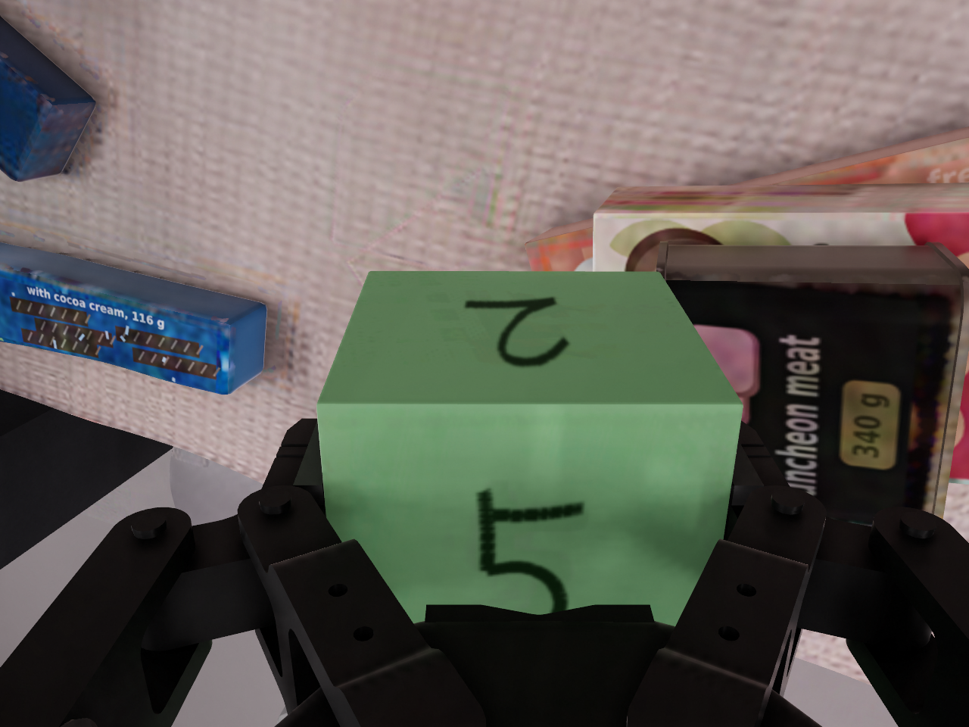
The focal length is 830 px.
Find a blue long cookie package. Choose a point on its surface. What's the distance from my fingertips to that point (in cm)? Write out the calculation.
Where the fingertips would meet: pixel (519, 434), depth ≈ 17.8 cm
Blue long cookie package: pixel (228, 339), depth ≈ 45.0 cm
Forward = object depth - fingertip depth = 45.0 - 17.8 = 27.2 cm
Right of the fingertips ≈ -14.6 cm
Down from the fingertips ≈ -2.8 cm
Total distance = sqrt(forward^2 + right^2 + down^2) = sqrt(27.2^2 + (-14.6)^2 + (-2.8)^2) = 31.0 cm
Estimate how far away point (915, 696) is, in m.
0.123
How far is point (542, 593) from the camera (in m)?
0.149
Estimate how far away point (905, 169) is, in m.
0.313
